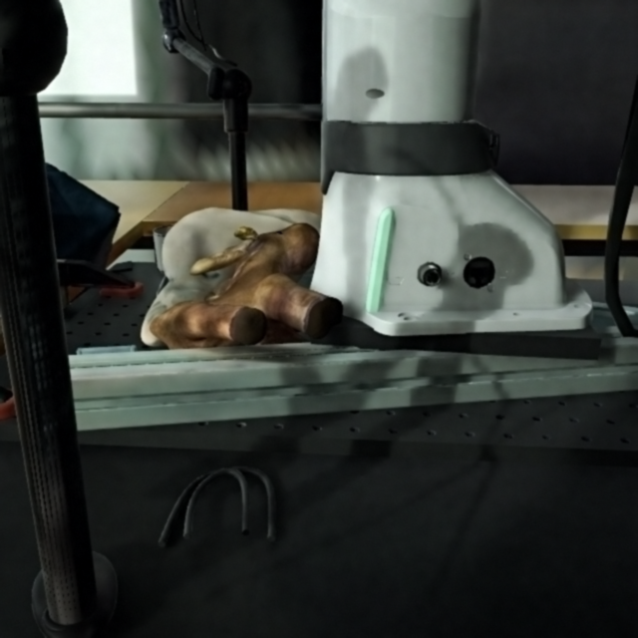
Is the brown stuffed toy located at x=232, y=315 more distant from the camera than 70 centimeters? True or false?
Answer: False.
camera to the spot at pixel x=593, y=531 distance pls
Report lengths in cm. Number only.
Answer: 36.1
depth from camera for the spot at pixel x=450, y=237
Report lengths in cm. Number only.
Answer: 45.7
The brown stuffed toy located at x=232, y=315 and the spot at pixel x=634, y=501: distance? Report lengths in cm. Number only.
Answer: 27.7
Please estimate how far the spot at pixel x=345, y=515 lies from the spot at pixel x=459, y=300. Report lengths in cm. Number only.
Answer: 18.5
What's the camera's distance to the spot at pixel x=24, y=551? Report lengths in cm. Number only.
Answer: 33.6
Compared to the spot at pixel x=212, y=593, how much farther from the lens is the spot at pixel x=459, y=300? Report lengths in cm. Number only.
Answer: 16.2
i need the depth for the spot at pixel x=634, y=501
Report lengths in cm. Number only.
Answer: 38.7
